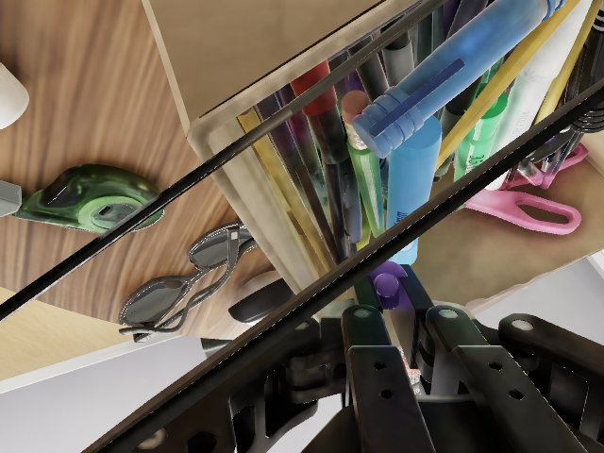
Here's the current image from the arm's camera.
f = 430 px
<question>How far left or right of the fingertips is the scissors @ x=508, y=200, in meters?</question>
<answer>Best guess: 0.101 meters to the right.</answer>
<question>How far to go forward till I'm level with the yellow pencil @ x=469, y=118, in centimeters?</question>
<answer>3.9 centimeters along the approach axis.</answer>
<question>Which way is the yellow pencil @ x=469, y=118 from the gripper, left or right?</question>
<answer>right</answer>
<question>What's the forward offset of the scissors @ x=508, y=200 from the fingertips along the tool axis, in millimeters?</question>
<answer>Around 111 millimeters to go.</answer>
